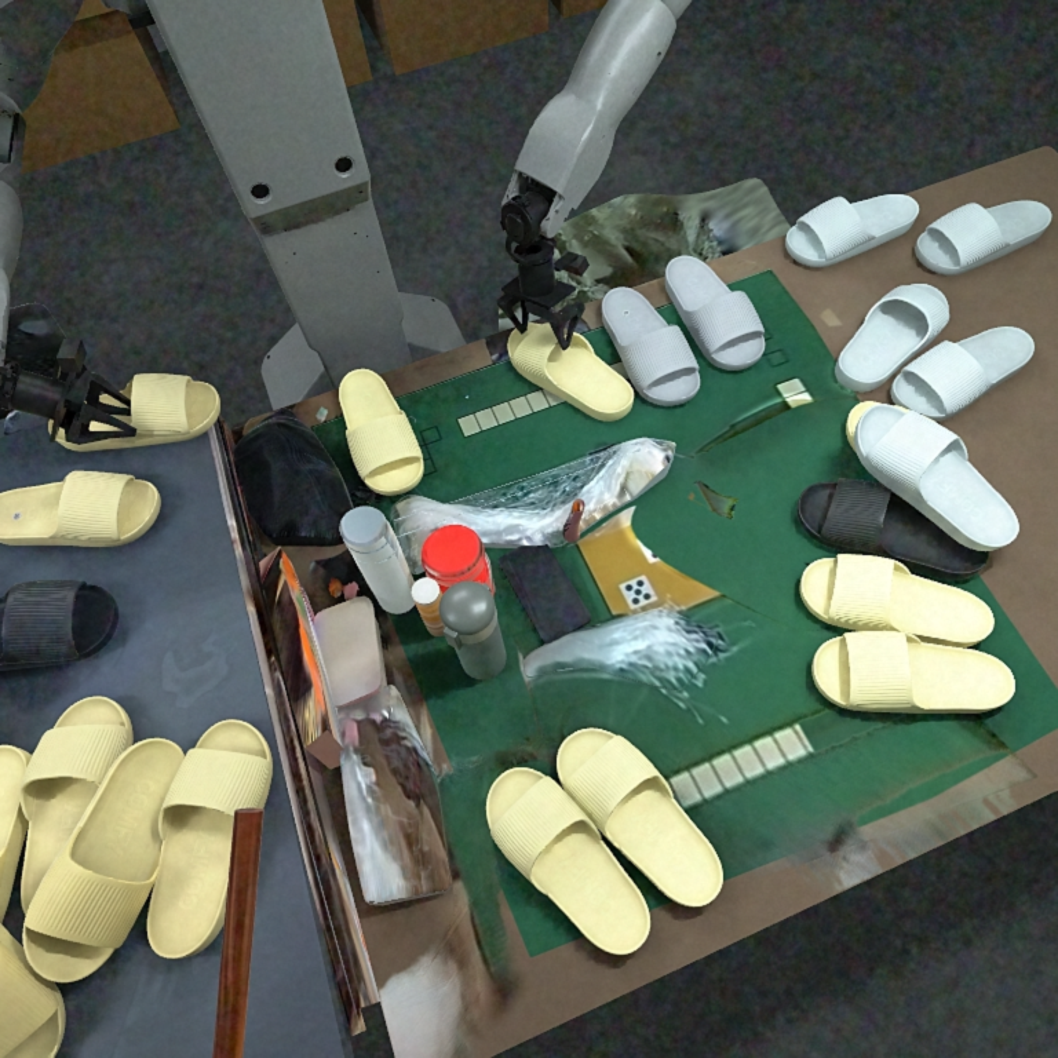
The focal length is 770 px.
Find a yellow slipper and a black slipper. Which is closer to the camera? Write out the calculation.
Yellow slipper: at (586, 374), depth ~ 130.8 cm
Black slipper: at (44, 624), depth ~ 98.6 cm
Compare the depths: 98.6 < 130.8
Answer: black slipper
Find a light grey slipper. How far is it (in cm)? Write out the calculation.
Position in the image: (666, 354)
Edges: (621, 359), (680, 330)
Span in pixels = sqrt((680 - 621)**2 + (359 - 330)**2) = 66 px
Real span ~ 10.9 cm
Depth = focal length * real span / span in pixels = 770 * 10.9 / 66 = 127.2 cm
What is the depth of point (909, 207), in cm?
144.6
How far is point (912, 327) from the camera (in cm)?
132.5
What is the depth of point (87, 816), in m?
0.857
